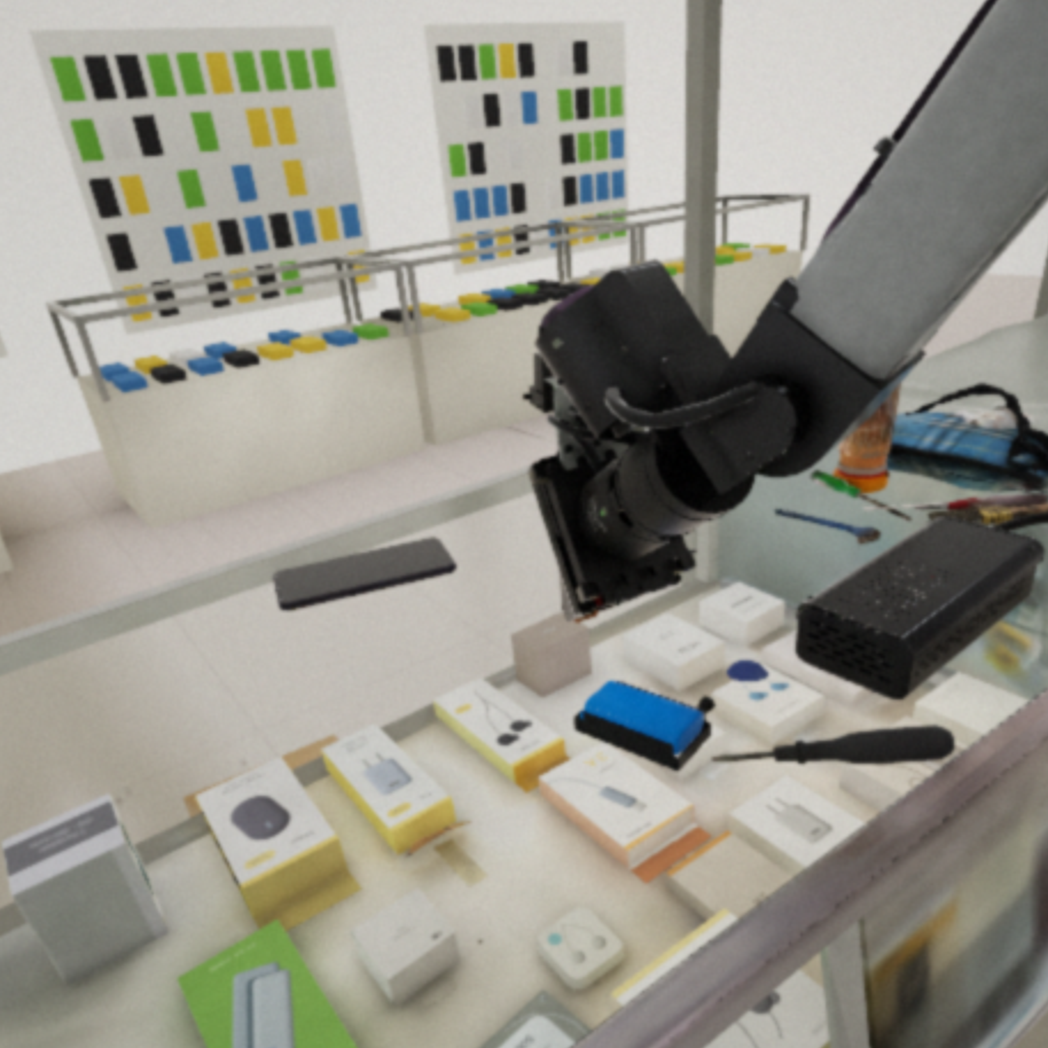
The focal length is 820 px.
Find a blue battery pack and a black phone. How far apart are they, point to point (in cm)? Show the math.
Blue battery pack: at (618, 709), depth ~ 51.3 cm
Black phone: at (434, 560), depth ~ 75.9 cm
Gap in the image plane ~ 18.3 cm
Depth gap = 75.9 - 51.3 = 24.6 cm
Total distance = sqrt(gap in the image plane**2 + depth gap**2) = sqrt(18.3**2 + 24.6**2) = 30.7 cm
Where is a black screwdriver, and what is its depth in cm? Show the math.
Pixel: (870, 753)
Edge pixels: (711, 758), (953, 741)
Span in pixels = sqrt((953 - 711)**2 + (758 - 741)**2) = 243 px
Actual span ~ 13.6 cm
Depth = focal length * actual span / span in pixels = 820 * 13.6 / 243 = 45.9 cm
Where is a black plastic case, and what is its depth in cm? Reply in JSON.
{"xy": [939, 604], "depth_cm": 53.9}
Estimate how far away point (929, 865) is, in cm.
46.1
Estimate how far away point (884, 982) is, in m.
0.454
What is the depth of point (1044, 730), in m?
0.493
